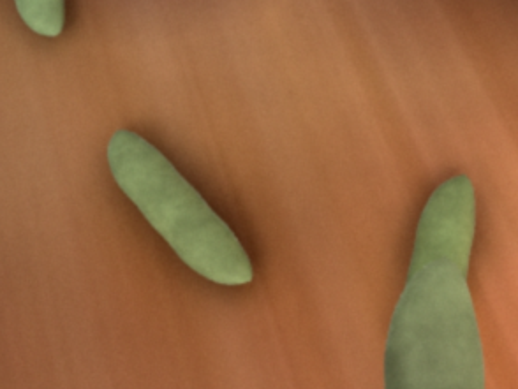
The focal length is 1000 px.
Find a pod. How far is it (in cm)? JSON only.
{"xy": [129, 150], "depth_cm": 23.4}
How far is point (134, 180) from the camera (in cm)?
23.0
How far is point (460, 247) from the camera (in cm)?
21.5
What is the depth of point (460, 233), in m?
0.216
